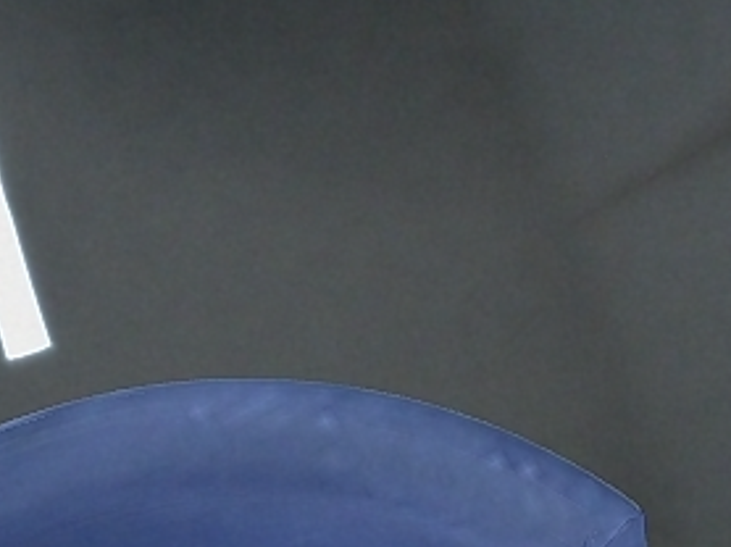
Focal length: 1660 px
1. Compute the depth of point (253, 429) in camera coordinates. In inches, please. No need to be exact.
3
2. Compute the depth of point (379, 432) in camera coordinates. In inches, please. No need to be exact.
3
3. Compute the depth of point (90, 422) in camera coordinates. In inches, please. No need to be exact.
3
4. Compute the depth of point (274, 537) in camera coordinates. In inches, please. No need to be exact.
3
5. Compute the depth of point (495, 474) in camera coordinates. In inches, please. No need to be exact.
3
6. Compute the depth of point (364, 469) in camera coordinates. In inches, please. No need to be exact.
3
